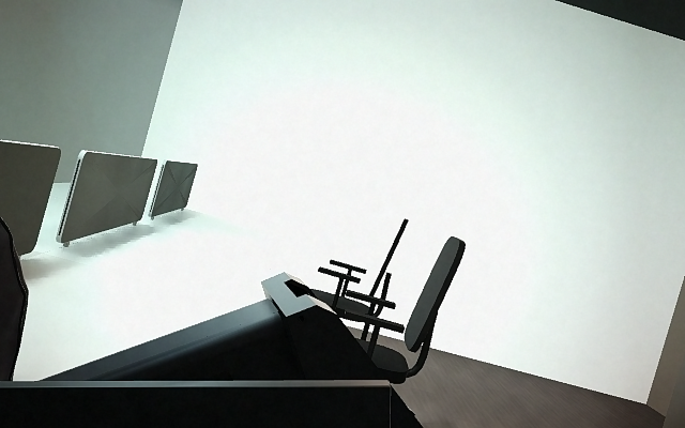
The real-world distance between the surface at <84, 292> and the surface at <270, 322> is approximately 5 ft.
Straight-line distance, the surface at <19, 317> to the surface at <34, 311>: 2 ft.
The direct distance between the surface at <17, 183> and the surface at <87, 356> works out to 2 ft.
